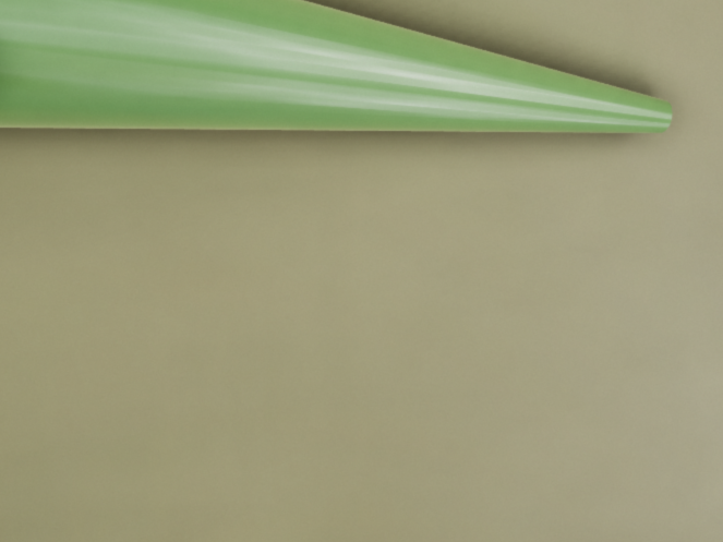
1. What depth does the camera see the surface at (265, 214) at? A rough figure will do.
Close to 0.13 m.
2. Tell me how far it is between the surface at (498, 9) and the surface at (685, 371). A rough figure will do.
Roughly 0.06 m.
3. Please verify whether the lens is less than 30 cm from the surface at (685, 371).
yes
